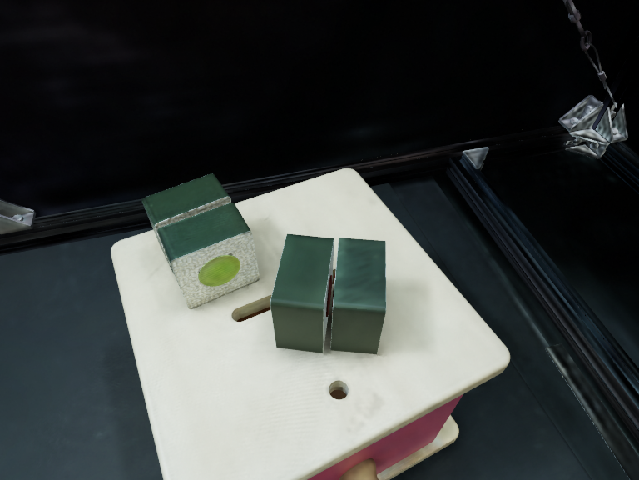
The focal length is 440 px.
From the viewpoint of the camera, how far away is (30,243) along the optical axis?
0.38 meters

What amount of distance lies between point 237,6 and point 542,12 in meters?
0.26

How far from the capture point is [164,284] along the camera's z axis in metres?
0.22

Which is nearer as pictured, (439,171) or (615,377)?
(615,377)

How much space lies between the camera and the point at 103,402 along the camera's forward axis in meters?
0.29

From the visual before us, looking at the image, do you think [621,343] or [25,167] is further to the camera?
[25,167]

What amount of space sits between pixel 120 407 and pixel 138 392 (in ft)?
0.04

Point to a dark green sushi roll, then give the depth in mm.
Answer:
[350, 305], 166 mm

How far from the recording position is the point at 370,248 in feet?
0.61

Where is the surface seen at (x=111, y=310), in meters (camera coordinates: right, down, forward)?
(-0.160, 0.054, 0.338)

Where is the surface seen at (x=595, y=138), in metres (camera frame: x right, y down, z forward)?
(0.286, -0.105, 0.454)

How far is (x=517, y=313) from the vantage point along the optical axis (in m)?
0.34

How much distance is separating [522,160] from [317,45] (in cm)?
25.7

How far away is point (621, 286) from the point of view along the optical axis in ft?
1.16

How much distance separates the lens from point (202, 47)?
320 millimetres

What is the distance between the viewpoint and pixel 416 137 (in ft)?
1.45

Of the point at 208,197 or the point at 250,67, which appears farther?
the point at 250,67

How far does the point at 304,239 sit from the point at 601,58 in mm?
412
